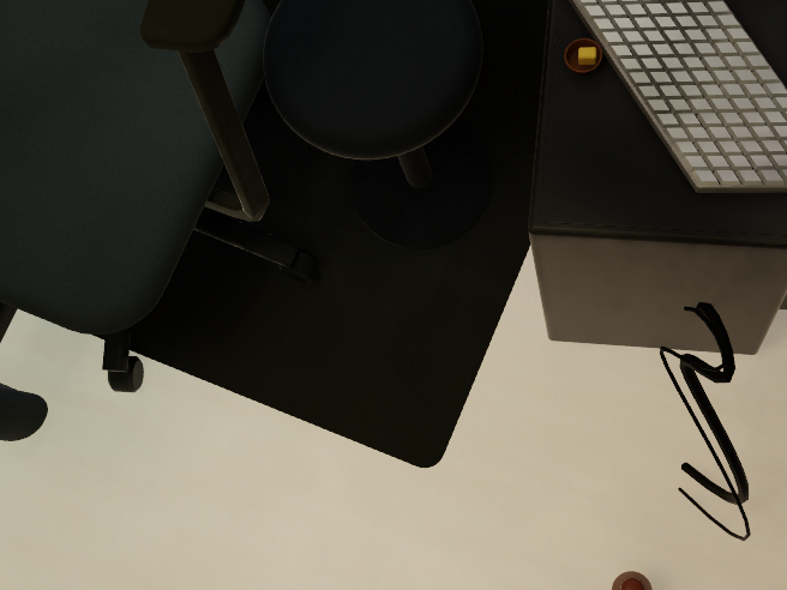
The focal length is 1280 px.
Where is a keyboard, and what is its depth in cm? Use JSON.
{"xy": [751, 145], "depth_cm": 135.4}
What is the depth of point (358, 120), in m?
1.500
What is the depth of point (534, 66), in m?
1.993
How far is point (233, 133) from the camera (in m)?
1.438
